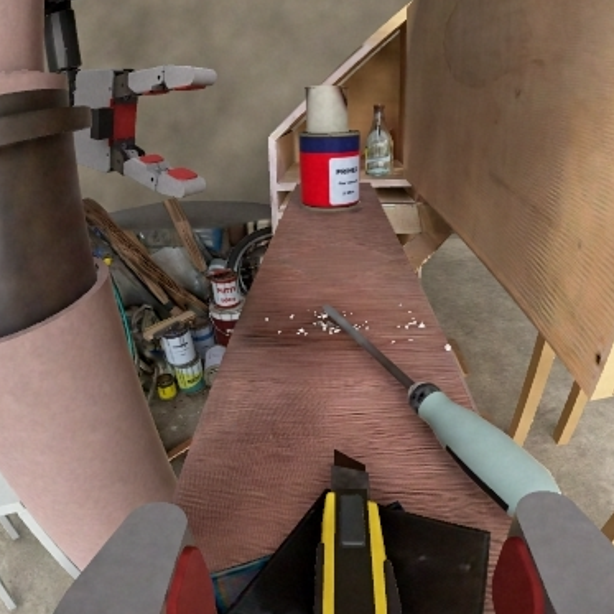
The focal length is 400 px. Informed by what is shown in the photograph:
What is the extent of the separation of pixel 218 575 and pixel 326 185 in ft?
1.902

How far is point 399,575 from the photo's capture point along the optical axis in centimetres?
13.6

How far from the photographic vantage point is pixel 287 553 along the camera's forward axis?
14.9 centimetres

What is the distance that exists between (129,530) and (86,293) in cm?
18.8

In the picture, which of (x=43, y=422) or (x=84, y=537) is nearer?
(x=43, y=422)

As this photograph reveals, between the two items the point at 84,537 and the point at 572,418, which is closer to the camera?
the point at 84,537

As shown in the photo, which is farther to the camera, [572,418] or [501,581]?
[572,418]

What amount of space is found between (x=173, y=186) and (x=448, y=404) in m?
0.373

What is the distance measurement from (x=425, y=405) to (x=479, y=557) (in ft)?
0.296

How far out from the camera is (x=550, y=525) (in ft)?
0.268

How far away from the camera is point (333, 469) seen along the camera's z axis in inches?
7.01

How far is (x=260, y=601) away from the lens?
12.9 centimetres

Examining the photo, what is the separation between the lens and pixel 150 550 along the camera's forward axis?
86 millimetres

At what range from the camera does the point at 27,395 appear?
8.03 inches

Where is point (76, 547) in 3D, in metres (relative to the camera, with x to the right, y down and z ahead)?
(-0.206, 0.210, 0.271)

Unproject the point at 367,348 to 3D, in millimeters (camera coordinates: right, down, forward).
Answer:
(42, 28, 274)

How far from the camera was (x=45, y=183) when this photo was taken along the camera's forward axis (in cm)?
19.4
